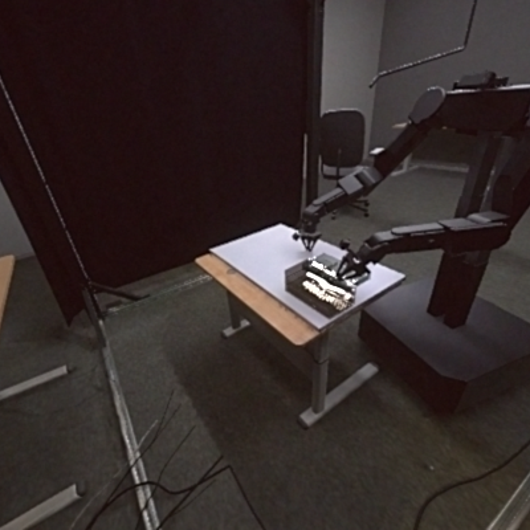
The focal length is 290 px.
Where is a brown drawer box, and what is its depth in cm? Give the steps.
Location: (322, 289)
Edges: (297, 263), (354, 300)
Size in pixels = √((354 − 297)² + (300 − 263)²) = 68 px
Physical size ≈ 25.1 cm
Distance from the camera = focal length × physical size ÷ size in pixels = 290 × 25.1 ÷ 68 = 107.0 cm
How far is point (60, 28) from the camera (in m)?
1.476
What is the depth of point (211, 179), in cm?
225.6
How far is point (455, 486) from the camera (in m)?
1.034
